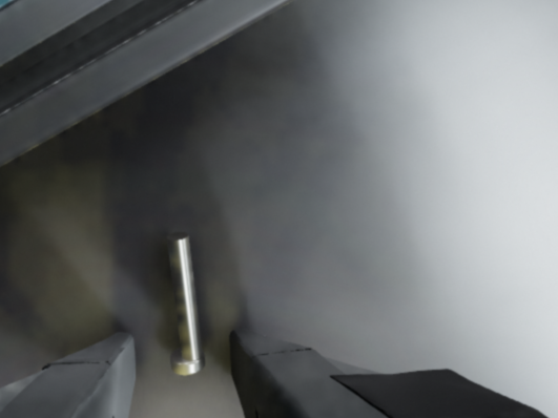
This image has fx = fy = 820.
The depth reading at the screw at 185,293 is 15.3cm.
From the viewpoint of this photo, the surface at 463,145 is 15.1cm away.
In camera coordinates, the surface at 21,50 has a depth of 11.7cm.
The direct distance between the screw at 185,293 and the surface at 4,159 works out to 4.5cm.
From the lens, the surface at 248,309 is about 16.2cm away.
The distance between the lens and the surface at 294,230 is 15.5cm.
